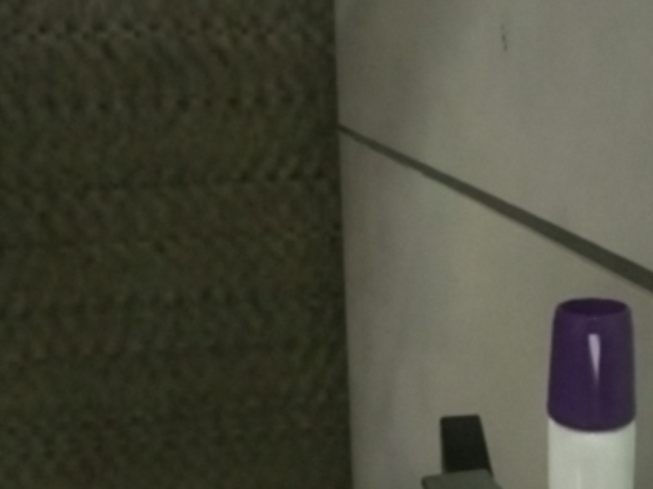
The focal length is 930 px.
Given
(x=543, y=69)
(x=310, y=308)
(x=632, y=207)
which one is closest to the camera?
(x=632, y=207)

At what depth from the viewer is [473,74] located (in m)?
0.509

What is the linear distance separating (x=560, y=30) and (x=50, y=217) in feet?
2.593

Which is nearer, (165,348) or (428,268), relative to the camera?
(428,268)

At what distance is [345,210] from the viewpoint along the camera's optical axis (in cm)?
106.2

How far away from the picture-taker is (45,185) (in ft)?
3.445

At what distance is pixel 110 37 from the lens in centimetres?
102.9

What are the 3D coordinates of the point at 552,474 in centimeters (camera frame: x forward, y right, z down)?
(19.0, 4.7, 4.8)

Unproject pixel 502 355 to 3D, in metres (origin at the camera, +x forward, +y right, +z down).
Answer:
(0.485, 0.093, 0.058)

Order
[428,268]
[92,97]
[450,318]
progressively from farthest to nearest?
[92,97]
[428,268]
[450,318]

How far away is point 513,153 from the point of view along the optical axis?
448 millimetres

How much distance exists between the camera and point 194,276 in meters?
1.089

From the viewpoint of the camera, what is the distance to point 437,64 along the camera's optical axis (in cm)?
59.0

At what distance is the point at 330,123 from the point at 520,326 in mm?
654

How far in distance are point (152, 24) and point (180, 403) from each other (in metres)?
0.438

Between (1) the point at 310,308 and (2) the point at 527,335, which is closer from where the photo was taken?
(2) the point at 527,335

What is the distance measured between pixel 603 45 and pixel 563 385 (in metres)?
0.192

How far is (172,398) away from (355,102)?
1.406ft

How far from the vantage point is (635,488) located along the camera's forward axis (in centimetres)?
32.9

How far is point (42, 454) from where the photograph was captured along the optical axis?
1.108m

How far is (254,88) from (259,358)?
31.7cm

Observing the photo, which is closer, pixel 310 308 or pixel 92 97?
pixel 92 97

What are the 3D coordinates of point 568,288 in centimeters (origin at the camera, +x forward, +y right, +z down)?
(38.5, 10.1, 1.8)
